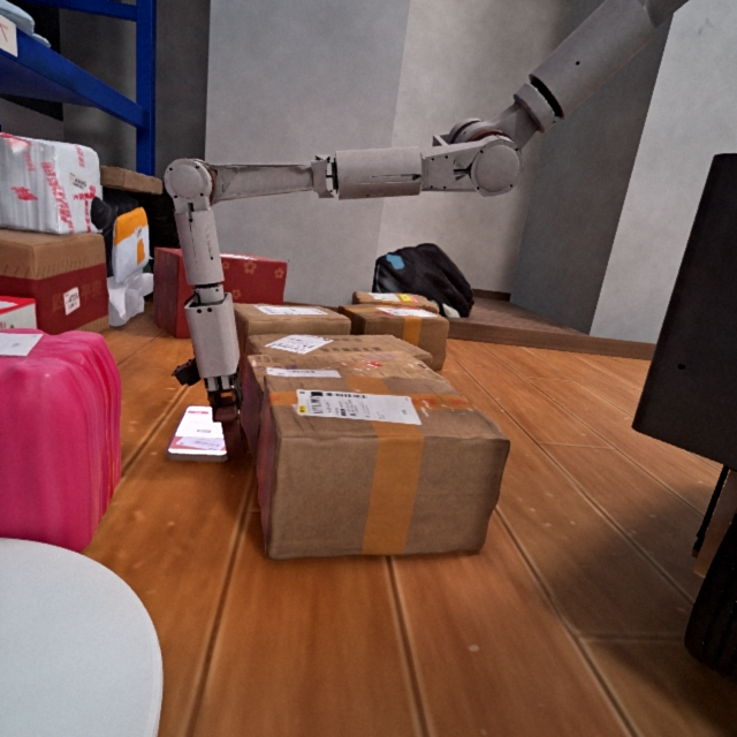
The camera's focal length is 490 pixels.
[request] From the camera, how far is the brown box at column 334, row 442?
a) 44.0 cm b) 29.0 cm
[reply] a
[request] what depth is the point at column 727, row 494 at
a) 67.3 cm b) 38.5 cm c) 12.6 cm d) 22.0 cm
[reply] b
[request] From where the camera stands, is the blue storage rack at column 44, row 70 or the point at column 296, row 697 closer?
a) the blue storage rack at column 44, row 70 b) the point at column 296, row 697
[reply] b
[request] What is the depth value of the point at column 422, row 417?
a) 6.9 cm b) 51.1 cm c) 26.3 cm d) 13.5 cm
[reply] b
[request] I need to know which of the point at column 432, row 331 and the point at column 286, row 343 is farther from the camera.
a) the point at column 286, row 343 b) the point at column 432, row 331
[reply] b
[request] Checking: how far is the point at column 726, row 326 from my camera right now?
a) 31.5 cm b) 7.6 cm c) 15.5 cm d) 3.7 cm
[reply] a
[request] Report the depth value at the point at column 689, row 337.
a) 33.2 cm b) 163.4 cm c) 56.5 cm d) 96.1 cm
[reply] a
